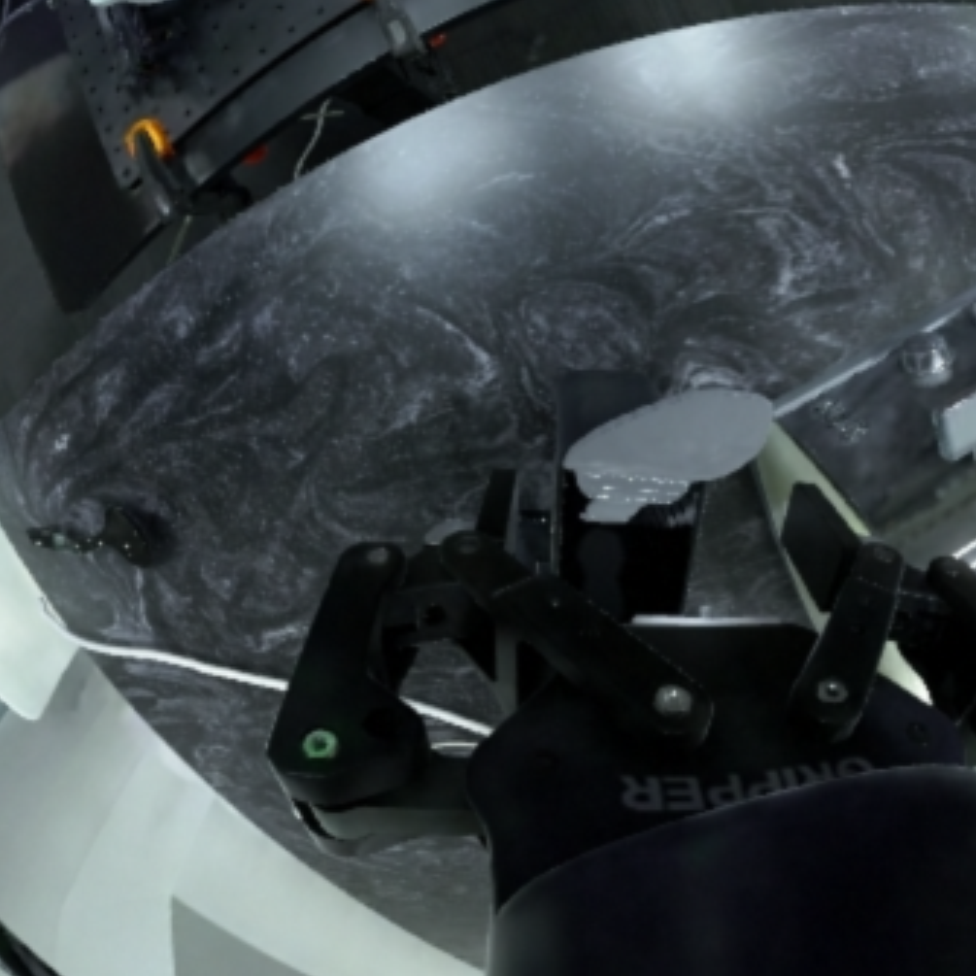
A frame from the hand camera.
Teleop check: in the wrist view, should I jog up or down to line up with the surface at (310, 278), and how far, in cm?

up 5.7

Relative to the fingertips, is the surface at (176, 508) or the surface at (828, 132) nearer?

surface at (828, 132)

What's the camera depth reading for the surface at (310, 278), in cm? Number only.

28.1

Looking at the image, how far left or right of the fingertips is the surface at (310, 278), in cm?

left 17.3

